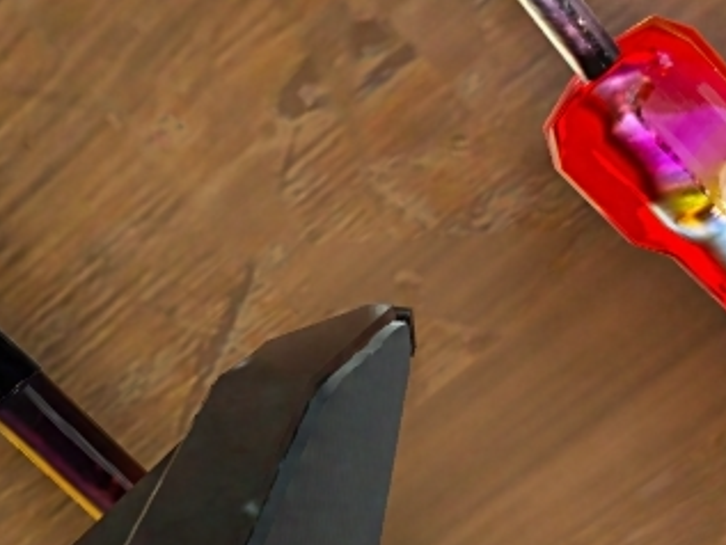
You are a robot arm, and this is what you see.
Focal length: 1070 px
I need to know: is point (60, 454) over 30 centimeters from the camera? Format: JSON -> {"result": false}
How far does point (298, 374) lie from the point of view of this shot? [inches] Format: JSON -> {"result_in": 3.3}
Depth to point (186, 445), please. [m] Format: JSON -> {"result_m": 0.077}
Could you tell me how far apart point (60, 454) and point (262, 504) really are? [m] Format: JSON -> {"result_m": 0.101}
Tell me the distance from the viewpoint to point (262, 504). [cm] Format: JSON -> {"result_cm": 7.2}
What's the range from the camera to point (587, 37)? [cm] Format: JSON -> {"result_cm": 12.5}
